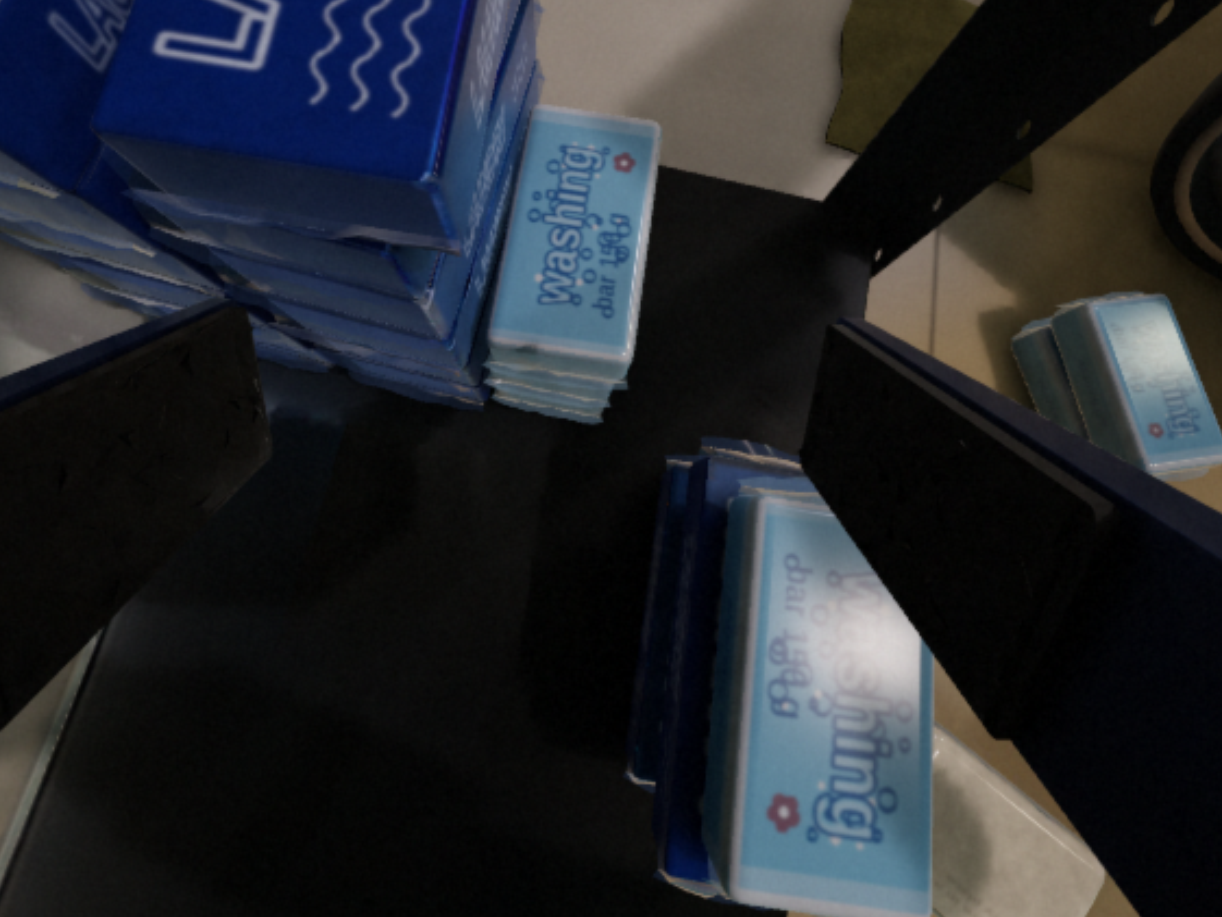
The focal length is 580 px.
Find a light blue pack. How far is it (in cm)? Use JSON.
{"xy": [560, 208], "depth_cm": 20.5}
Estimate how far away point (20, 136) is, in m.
0.114
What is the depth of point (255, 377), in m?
0.090
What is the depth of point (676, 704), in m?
0.177
